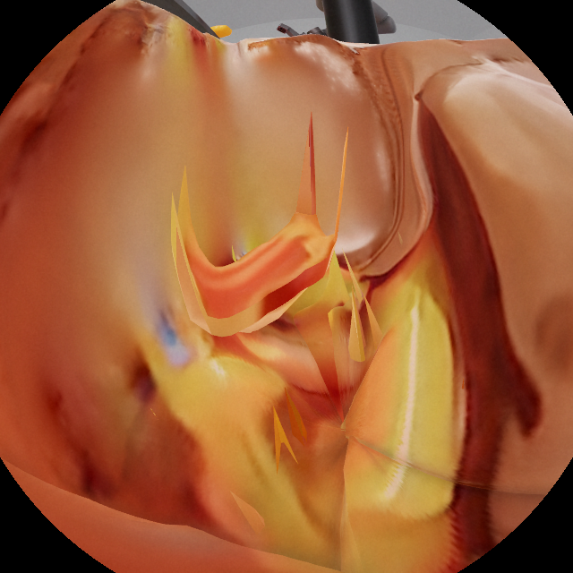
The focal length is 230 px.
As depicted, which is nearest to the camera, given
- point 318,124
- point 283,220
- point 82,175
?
point 82,175

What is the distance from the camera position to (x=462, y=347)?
62 millimetres

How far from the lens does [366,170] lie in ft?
0.63

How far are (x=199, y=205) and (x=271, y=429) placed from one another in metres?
0.16

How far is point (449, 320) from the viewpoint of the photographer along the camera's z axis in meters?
0.07

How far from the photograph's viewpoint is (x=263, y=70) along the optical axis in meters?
0.16

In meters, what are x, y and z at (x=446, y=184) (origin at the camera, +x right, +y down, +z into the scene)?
(0.087, -0.055, 0.095)

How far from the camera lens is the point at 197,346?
0.09 metres

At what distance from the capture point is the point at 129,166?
0.278 feet

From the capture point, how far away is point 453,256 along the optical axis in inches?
3.53

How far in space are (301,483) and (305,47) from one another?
319mm

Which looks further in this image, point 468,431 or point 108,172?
point 108,172

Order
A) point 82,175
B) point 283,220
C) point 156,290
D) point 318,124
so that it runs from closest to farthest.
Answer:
1. point 82,175
2. point 156,290
3. point 318,124
4. point 283,220

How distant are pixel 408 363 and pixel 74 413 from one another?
121mm

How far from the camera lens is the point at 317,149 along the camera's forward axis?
202 millimetres

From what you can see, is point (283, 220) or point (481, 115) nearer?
point (481, 115)

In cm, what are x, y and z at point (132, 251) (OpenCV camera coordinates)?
(-7.2, -1.7, 9.0)

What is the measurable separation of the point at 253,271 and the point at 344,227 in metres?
0.14

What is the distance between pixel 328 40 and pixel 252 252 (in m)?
0.24

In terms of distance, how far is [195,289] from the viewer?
92mm

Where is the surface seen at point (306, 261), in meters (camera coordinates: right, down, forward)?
(0.010, -0.013, 0.117)

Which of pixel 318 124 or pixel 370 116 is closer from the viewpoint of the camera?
pixel 370 116

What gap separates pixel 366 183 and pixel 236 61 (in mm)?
204
